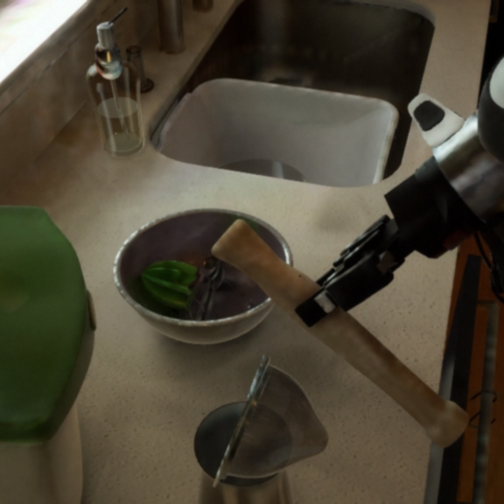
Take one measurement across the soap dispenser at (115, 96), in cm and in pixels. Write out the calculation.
Physical span ≈ 19.4 cm
Edge pixels: (102, 22), (126, 156)
Apparent span = sqrt((126 - 102)^2 + (156 - 22)^2) = 136 px
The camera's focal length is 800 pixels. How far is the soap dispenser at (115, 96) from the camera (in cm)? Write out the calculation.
Distance = focal length * physical span / apparent span = 800 * 19.4 / 136 = 114.1 cm
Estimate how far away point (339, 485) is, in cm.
77.4
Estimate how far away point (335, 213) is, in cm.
109.8
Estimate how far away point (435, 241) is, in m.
0.66
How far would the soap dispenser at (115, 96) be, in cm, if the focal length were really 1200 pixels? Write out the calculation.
Distance = focal length * physical span / apparent span = 1200 * 19.4 / 136 = 171.2 cm
